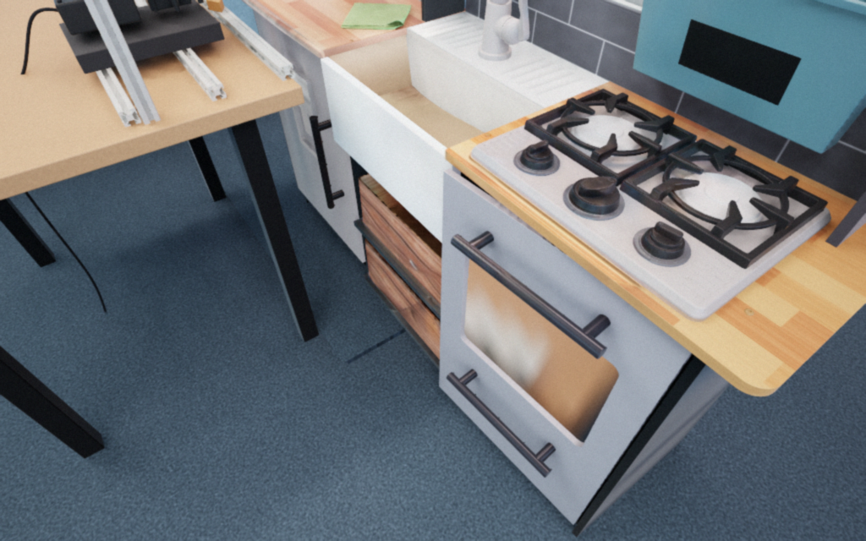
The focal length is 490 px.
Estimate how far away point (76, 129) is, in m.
0.61
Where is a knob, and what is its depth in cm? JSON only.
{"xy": [597, 188], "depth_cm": 47.6}
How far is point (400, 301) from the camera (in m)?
1.04
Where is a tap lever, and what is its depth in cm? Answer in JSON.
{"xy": [512, 30], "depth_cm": 69.7}
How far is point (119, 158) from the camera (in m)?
0.60
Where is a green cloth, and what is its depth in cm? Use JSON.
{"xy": [377, 20], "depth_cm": 84.6}
